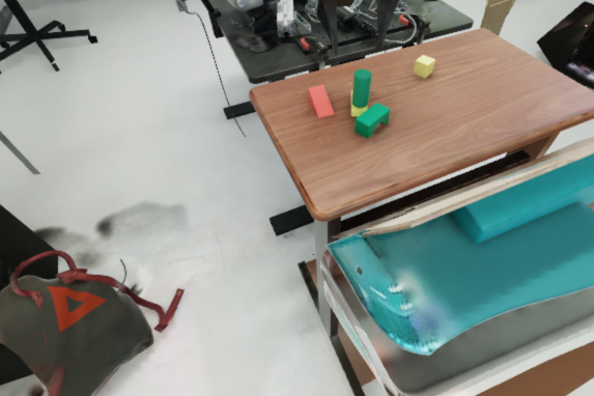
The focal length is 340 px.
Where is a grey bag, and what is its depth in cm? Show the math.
Location: (71, 316)
Edges: (23, 261), (125, 363)
Size in pixels = √((125 - 23)² + (363 - 261)²) = 144 px
Actual size ≈ 37.9 cm
Distance = focal length · actual size / size in pixels = 340 · 37.9 / 144 = 89.5 cm
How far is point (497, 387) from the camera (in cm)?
45.4
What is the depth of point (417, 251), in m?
0.435
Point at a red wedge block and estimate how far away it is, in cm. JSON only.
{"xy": [321, 96], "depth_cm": 62.7}
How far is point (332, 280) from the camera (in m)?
0.459
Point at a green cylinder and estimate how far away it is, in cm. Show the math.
Location: (363, 87)
Edges: (360, 107), (363, 69)
Size in pixels = √((363 - 360)² + (107 - 69)²) = 38 px
Actual size ≈ 6.5 cm
Distance = focal length · actual size / size in pixels = 340 · 6.5 / 38 = 58.2 cm
